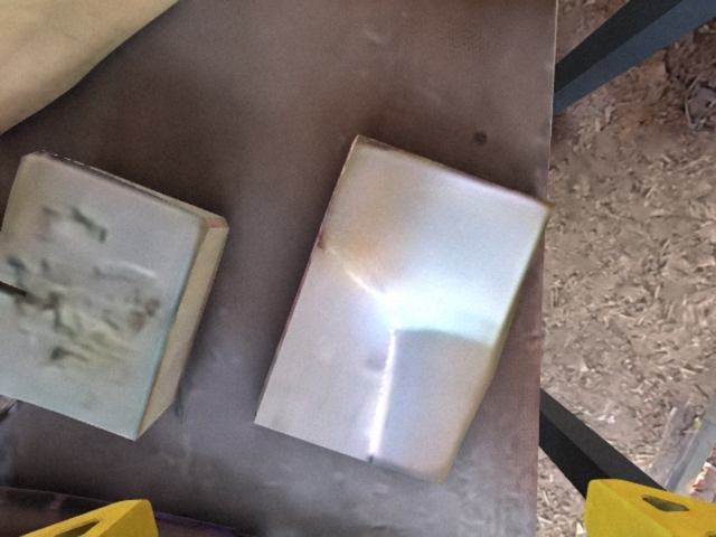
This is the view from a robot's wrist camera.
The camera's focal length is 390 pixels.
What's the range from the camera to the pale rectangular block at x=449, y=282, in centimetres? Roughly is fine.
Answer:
It's 16 cm away.
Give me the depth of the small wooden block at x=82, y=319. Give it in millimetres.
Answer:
The camera is 138 mm from the small wooden block at x=82, y=319.
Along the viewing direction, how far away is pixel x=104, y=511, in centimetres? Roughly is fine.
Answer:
Its depth is about 8 cm.
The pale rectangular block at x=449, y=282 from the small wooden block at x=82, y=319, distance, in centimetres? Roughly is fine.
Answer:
I'd say 13 cm.
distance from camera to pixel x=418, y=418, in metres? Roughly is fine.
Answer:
I'd say 0.16 m.
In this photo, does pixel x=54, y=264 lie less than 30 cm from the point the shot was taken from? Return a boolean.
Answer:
true
